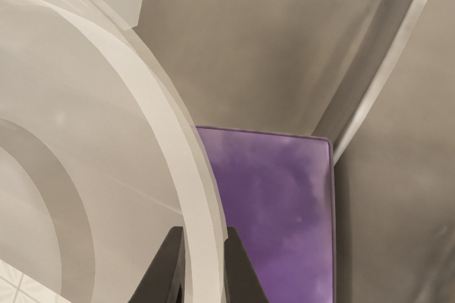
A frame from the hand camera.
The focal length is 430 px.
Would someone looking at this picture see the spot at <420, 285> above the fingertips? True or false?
false
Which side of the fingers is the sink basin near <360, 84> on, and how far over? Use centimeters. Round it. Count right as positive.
9
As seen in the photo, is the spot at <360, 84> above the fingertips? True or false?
true
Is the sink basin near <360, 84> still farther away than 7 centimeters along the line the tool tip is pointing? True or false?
true
